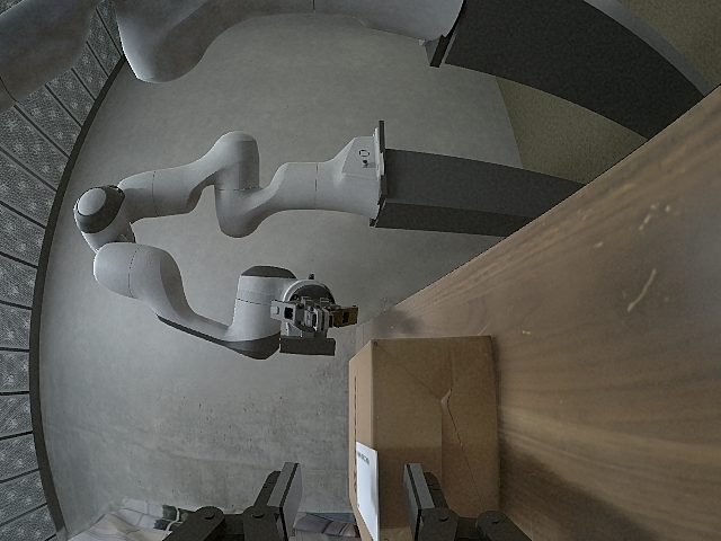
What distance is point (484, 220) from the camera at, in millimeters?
Roughly 705 mm.
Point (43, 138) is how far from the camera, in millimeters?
Roughly 852 mm.
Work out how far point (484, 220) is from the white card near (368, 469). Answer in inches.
Somewhere around 26.4 in.
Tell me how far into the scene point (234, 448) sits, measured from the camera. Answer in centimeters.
It's 97.8 cm away.
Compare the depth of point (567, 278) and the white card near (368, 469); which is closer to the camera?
It looks like point (567, 278) is nearer.
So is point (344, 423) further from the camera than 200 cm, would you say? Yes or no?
no
